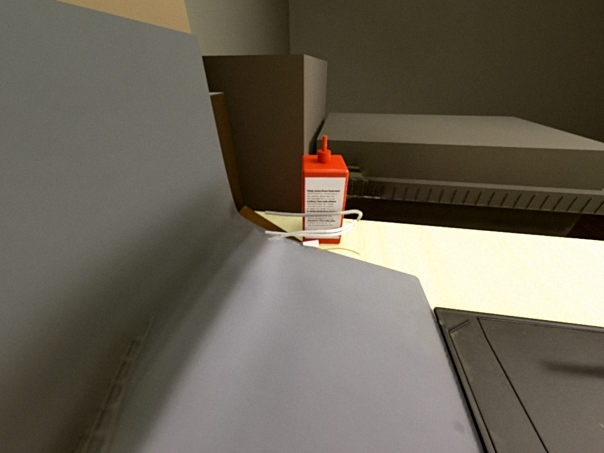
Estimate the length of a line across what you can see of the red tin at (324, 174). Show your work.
True size ≈ 6.2 cm
Opposite edges: (302, 174), (348, 174)
Size in pixels = 348 − 302 = 46 px
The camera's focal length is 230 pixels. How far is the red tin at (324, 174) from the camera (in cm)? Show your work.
Distance = focal length × true size ÷ size in pixels = 230 × 6.2 ÷ 46 = 31.0 cm
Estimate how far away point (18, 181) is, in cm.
12.1
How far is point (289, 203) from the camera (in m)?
0.487
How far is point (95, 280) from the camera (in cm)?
16.4
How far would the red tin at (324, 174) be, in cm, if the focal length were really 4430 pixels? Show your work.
Distance = focal length × true size ÷ size in pixels = 4430 × 6.2 ÷ 46 = 597.1 cm
